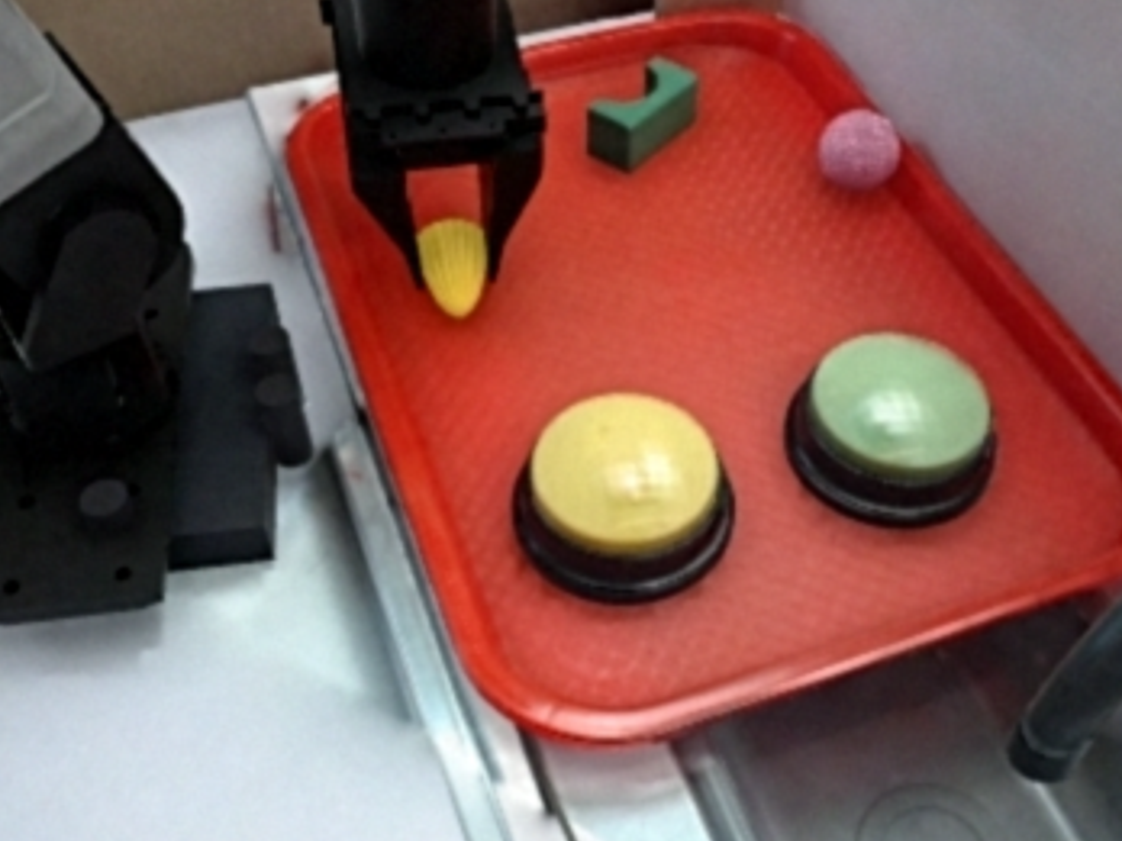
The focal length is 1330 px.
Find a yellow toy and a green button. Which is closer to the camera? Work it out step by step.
Yellow toy: pixel (440, 252), depth ≈ 60.0 cm
Green button: pixel (859, 414), depth ≈ 52.9 cm
Comparison: 52.9 < 60.0
Closer: green button
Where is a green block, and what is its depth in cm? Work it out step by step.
Position in the image: (646, 130)
Opposite edges: (590, 155), (693, 74)
Size in pixels = √((693 - 590)² + (155 - 74)²) = 131 px
Actual size ≈ 6.8 cm
Depth = focal length × actual size / size in pixels = 1330 × 6.8 / 131 = 69.0 cm
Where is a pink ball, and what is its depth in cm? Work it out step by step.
Position in the image: (852, 136)
Opposite edges: (859, 110), (859, 193)
Size in pixels = 193 - 110 = 83 px
Actual size ≈ 4.1 cm
Depth = focal length × actual size / size in pixels = 1330 × 4.1 / 83 = 65.7 cm
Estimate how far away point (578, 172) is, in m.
0.683
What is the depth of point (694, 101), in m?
0.701
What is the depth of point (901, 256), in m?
0.646
